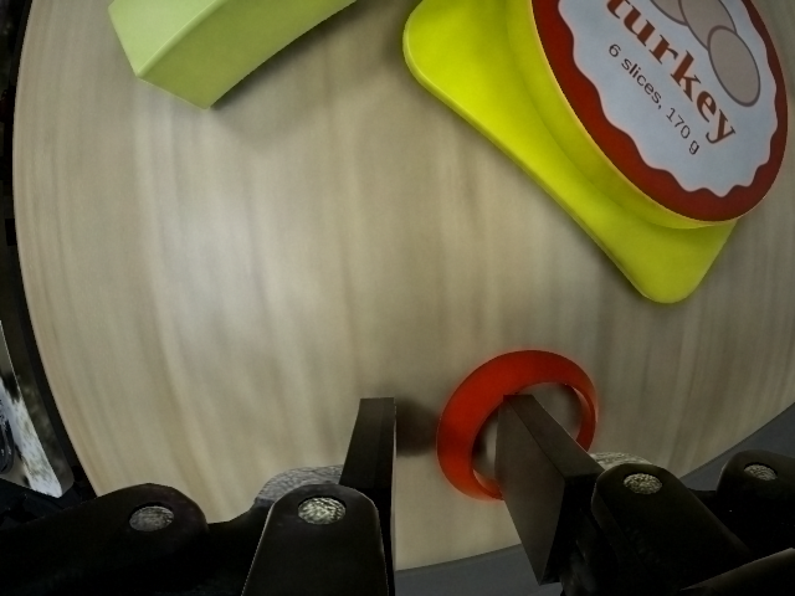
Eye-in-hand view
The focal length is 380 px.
required end effector move to reach pixel (127, 417) ... left by 0.089 m, then down by 0.004 m, then forward by 0.006 m
L/R of pixel (230, 489) w.r.t. gripper ... left
lateral and vertical end effector move to pixel (138, 430) ... left by 0.086 m, then down by 0.007 m
remaining TCP advance to pixel (138, 430) ... 0.006 m
